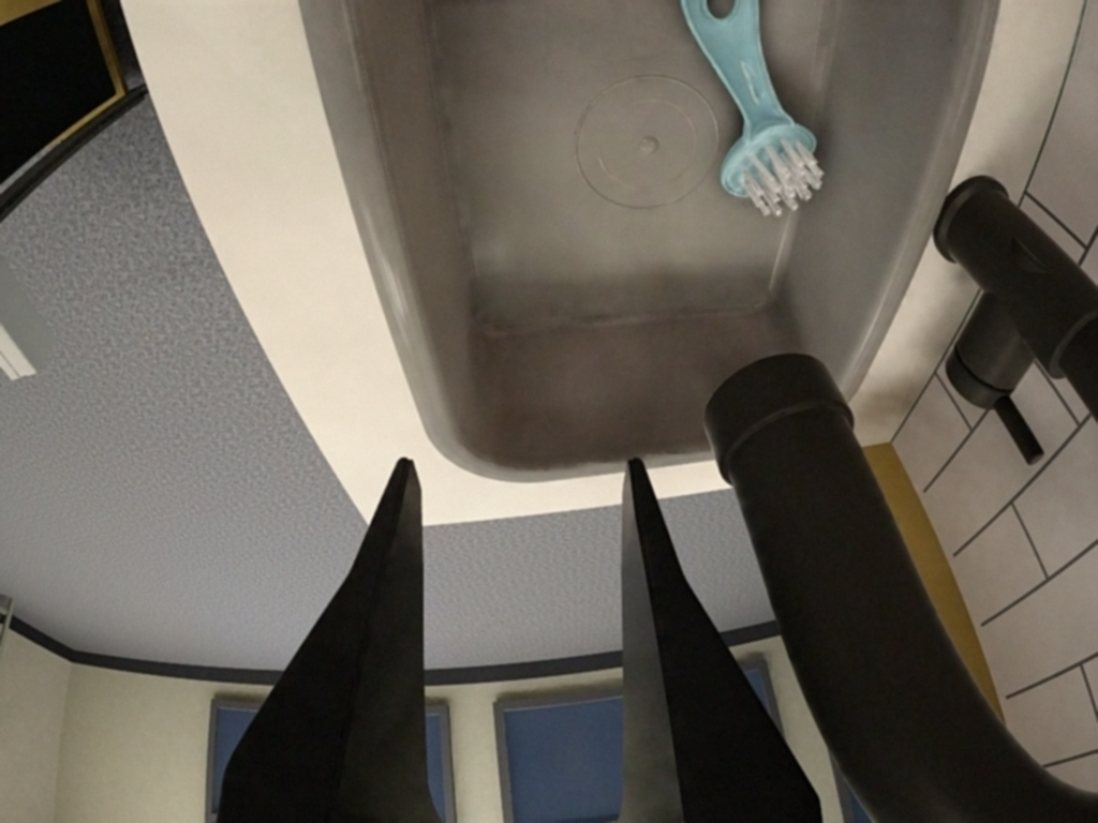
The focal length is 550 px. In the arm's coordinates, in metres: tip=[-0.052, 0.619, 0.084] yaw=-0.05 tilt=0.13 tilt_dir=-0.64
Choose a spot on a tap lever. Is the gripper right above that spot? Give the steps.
Tap lever: at (1009, 410)
Going straight down, the gripper lands at: (496, 187)
Offset right in the picture ≈ 0.165 m
Offset up in the picture ≈ -0.011 m
Picture right, in the arm's axes = (cos(yaw), sin(yaw)) = (cos(-0.05), sin(-0.05)) = (0.999, -0.050)
Picture up, in the arm's axes = (-sin(yaw), cos(yaw)) = (0.050, 0.999)
Move = offset right × picture right + offset up × picture up = 0.165 × (0.999, -0.050) + (-0.011) × (0.050, 0.999) = (0.164, -0.019) m
New position = tip + move = (-0.052, 0.619) + (0.164, -0.019) = (0.112, 0.600) m
Length of the move = √(0.164² + (-0.019)²) = 0.165 m
Lined up (within 0.02 m)? 0.165 ≥ 0.02, so no
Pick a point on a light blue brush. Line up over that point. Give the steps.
Light blue brush: at (768, 141)
Going straight down, the gripper lands at: (496, 187)
Offset right in the picture ≈ 0.099 m
Offset up in the picture ≈ 0.028 m
Picture right, in the arm's axes = (cos(yaw), sin(yaw)) = (cos(-0.05), sin(-0.05)) = (0.999, -0.050)
Picture up, in the arm's axes = (-sin(yaw), cos(yaw)) = (0.050, 0.999)
Move = offset right × picture right + offset up × picture up = 0.099 × (0.999, -0.050) + 0.028 × (0.050, 0.999) = (0.100, 0.023) m
New position = tip + move = (-0.052, 0.619) + (0.100, 0.023) = (0.048, 0.642) m
Length of the move = √(0.100² + 0.023²) = 0.103 m
Lined up before the move (within 0.02 m)? 0.103 ≥ 0.02, so no
